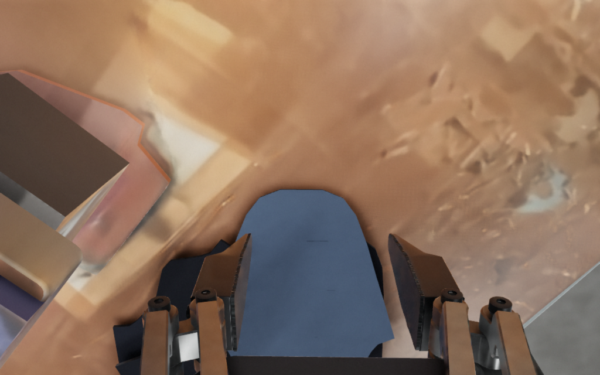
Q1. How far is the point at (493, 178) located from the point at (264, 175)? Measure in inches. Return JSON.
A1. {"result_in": 5.1}

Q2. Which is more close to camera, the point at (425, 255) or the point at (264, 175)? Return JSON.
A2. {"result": "point at (425, 255)"}

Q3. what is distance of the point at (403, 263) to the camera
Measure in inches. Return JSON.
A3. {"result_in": 7.3}

